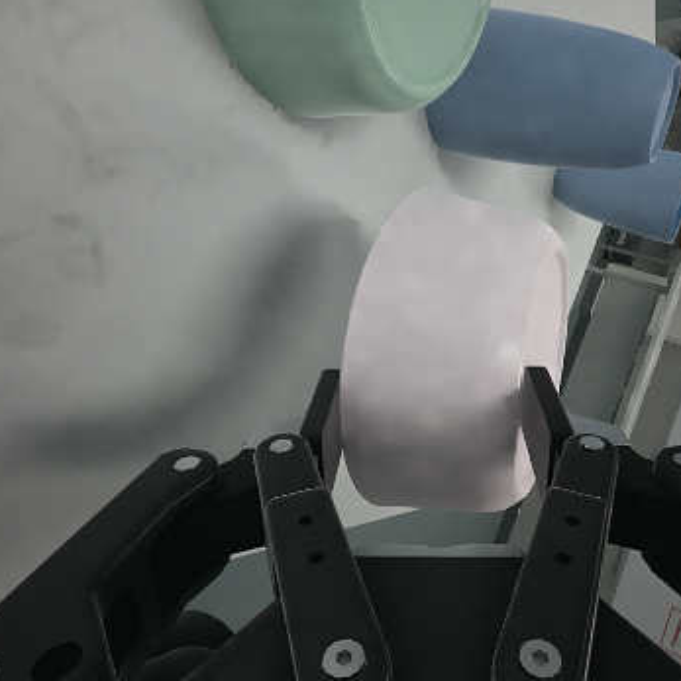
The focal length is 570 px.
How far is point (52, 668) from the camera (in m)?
0.079
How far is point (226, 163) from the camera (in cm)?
19.2
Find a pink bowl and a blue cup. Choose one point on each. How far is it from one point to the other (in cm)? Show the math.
Pink bowl: pixel (473, 299), depth ≈ 15.6 cm
Blue cup: pixel (526, 59), depth ≈ 26.0 cm
Offset in the image plane ≈ 11.5 cm
Depth offset = 26.0 - 15.6 = 10.4 cm
Distance = √(offset in the image plane² + depth offset²) = √(11.5² + 10.4²) = 15.5 cm
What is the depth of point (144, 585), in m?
0.102
